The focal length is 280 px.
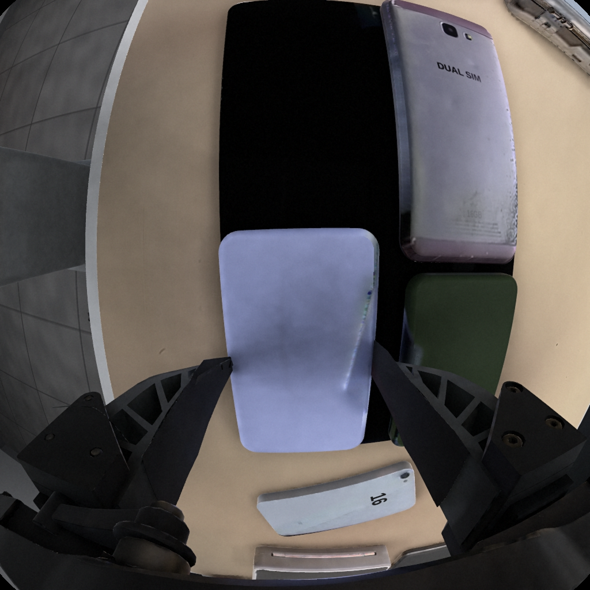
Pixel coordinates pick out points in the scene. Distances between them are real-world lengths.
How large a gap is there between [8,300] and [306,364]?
1.645 meters

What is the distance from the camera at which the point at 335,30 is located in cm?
9.2

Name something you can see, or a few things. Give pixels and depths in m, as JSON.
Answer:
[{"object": "lavender slab", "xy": [286, 341], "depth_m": 0.117}, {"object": "white phone", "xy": [347, 495], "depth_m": 0.154}]

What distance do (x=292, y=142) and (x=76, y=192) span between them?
208mm

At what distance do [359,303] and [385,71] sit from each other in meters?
0.111

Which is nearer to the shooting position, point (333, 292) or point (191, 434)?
point (191, 434)

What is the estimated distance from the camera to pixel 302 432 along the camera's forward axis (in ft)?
0.423

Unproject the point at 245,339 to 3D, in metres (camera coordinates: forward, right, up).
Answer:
(0.117, -0.021, -0.019)

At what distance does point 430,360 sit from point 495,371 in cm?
4.8

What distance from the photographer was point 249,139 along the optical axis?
10.6cm

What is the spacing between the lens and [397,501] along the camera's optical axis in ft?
0.520

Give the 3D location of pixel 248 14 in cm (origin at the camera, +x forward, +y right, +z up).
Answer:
(8.8, -2.4, 14.1)

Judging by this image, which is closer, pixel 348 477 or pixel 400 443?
pixel 400 443

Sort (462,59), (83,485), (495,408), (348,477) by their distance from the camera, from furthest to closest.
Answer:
(348,477) → (462,59) → (495,408) → (83,485)

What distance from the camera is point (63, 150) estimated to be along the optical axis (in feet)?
2.438

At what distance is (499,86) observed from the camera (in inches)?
3.48

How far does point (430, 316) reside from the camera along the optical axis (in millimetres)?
114

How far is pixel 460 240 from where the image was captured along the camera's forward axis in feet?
0.355
